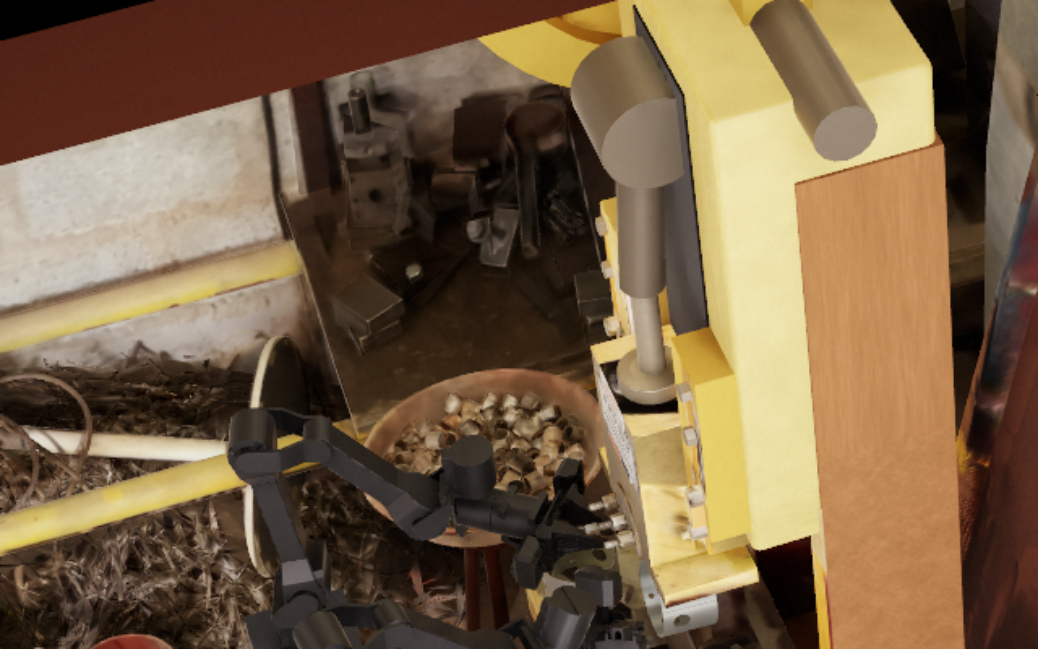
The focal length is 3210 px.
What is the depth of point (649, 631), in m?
4.209
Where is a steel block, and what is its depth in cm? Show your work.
Location: (372, 302)
Endpoints: (348, 284), (389, 337)
Size in pixels = sqrt((389 - 348)^2 + (337 - 284)^2) = 67 px
Real size ≈ 11.0 cm
Depth = focal length * real size / size in pixels = 3210 * 11.0 / 67 = 527.0 cm
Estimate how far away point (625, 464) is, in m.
3.918
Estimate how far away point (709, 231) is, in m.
3.567
